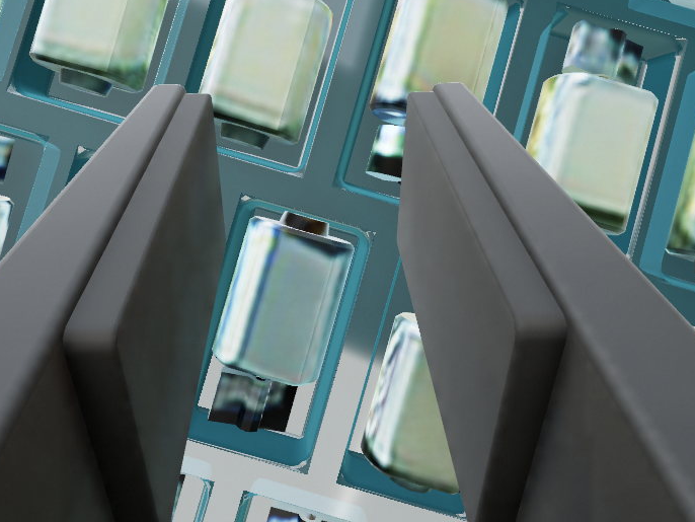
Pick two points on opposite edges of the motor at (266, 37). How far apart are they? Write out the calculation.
Real size: about 1.9 cm
Endpoints: (218, 23), (323, 54)
Size in pixels = sqrt((323 - 218)^2 + (54 - 23)^2) = 109 px
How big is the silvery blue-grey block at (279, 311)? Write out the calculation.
Real size: about 4.0 cm
Endpoints: (245, 431), (306, 217)
Size in pixels = sqrt((306 - 245)^2 + (431 - 217)^2) = 223 px
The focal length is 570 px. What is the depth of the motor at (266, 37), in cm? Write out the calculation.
Depth = focal length * real size / size in pixels = 570 * 1.9 / 109 = 9.9 cm
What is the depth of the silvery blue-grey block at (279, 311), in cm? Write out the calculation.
Depth = focal length * real size / size in pixels = 570 * 4.0 / 223 = 10.2 cm
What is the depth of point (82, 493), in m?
0.035
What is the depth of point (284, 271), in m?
0.096
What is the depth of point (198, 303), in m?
0.058
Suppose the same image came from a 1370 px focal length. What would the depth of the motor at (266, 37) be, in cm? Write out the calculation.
Depth = focal length * real size / size in pixels = 1370 * 1.9 / 109 = 23.9 cm
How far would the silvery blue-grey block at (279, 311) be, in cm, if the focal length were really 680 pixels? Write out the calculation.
Depth = focal length * real size / size in pixels = 680 * 4.0 / 223 = 12.2 cm
